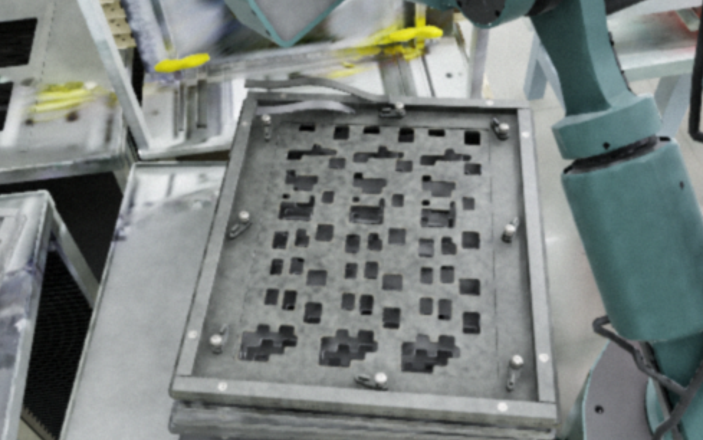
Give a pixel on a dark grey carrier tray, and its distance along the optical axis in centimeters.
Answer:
(505, 373), 46.5 centimeters

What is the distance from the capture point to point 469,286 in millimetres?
527

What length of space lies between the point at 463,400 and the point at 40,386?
737mm

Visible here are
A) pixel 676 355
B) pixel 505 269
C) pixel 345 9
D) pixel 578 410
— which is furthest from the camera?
pixel 578 410

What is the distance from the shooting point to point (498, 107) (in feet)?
1.947

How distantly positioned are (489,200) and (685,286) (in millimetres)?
207

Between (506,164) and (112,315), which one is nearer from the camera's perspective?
(506,164)

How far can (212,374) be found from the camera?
0.471 m

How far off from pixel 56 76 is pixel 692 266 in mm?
721

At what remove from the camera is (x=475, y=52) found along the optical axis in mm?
701

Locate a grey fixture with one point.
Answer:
(367,433)

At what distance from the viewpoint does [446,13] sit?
79.3 centimetres

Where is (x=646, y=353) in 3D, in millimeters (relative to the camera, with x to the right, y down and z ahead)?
(153, 69, 387)

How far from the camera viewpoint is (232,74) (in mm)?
812

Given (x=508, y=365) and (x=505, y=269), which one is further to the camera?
(x=505, y=269)

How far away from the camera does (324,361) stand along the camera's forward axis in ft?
1.699

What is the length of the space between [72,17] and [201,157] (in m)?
0.266

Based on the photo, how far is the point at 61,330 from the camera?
34.73 inches

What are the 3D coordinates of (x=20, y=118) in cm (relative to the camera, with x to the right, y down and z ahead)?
(-36.3, -11.1, 79.7)
